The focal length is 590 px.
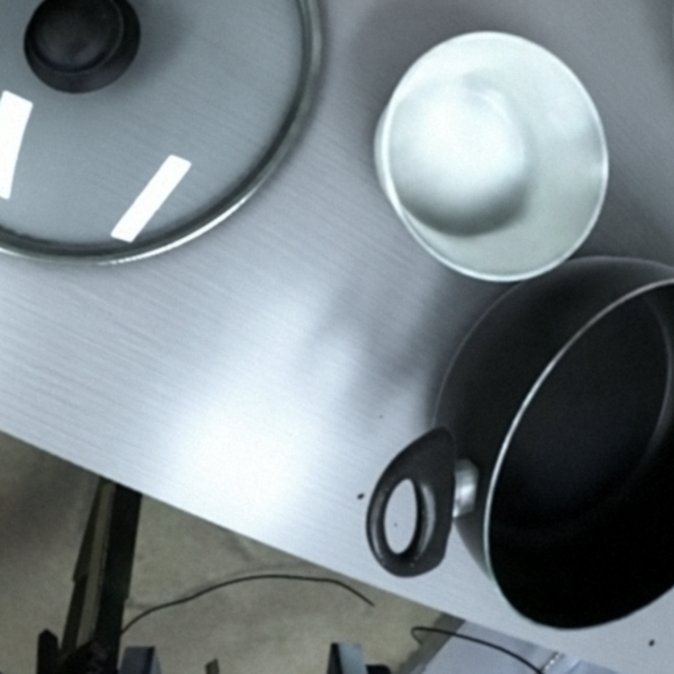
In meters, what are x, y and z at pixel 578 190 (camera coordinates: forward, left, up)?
(0.320, -0.139, 0.087)

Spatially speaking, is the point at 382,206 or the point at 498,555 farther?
the point at 498,555

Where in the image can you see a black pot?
[553, 395]

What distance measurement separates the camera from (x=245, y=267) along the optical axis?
0.342 metres

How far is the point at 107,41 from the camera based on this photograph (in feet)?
0.786

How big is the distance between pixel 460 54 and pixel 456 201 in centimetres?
9.3

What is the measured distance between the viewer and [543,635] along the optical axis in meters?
0.500

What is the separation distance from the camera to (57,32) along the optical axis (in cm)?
23.0

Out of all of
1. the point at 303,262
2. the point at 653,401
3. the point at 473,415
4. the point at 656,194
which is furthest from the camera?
the point at 653,401

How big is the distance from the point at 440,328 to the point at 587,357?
0.123 m

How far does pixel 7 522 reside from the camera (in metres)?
1.295

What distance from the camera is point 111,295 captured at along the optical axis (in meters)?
0.327

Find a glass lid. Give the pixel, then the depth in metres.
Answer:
[94,135], 0.275 metres

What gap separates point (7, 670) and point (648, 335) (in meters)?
1.898

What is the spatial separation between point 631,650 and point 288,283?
0.560 metres

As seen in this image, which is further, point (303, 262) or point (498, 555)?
point (498, 555)

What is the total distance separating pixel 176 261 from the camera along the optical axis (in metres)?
0.331

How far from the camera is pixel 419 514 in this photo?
290 millimetres

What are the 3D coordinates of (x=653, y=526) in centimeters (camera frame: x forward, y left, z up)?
(42.1, -26.2, -14.0)
